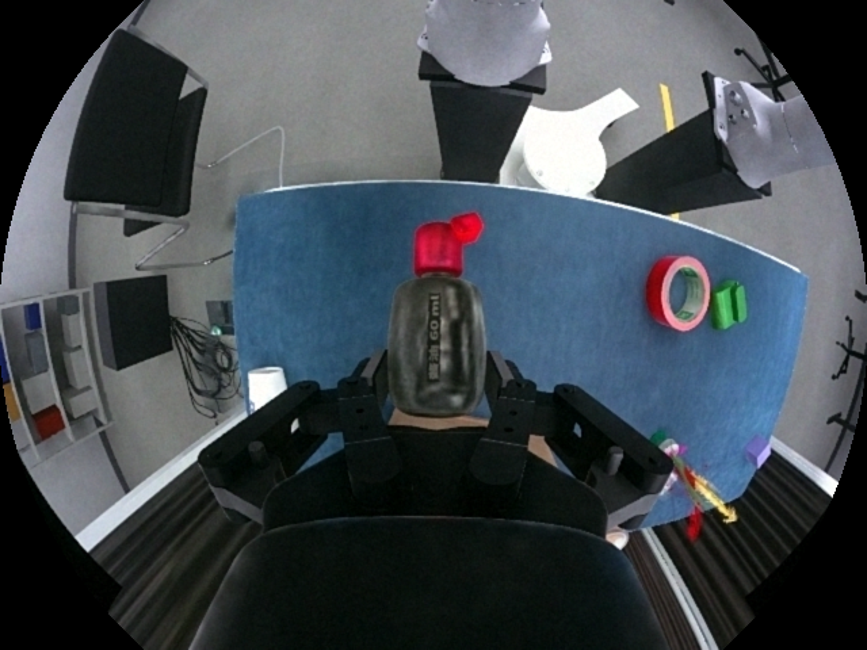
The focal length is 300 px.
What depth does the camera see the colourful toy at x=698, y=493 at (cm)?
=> 23
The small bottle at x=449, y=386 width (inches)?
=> 2
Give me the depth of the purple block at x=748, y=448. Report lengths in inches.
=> 14
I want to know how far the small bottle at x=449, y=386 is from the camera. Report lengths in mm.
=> 136
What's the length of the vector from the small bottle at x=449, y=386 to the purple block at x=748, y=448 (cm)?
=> 78
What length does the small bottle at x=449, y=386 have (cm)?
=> 10
